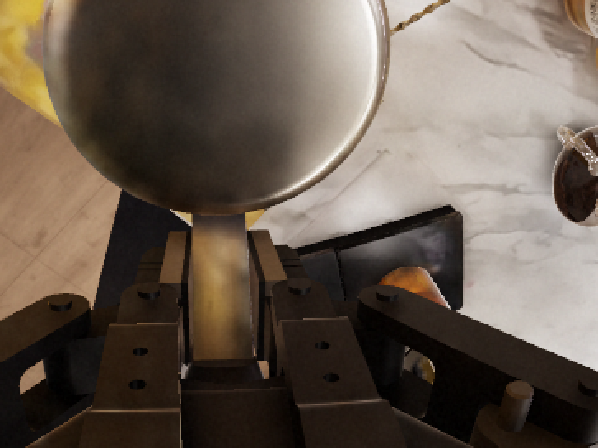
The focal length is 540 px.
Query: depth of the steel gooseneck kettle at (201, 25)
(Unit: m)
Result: 0.114 m
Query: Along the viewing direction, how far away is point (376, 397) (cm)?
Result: 7.4 cm
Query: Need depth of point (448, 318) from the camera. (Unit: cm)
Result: 10.5 cm
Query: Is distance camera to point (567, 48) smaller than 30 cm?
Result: no
